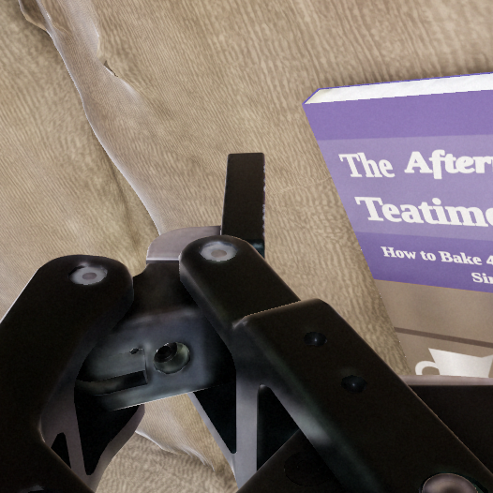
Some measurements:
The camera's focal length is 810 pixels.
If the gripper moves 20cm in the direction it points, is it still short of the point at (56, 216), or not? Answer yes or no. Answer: Yes
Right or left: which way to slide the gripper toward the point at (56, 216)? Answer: Left
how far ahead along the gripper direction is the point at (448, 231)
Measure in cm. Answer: 9cm
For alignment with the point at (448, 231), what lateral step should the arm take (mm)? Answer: Right by 36mm
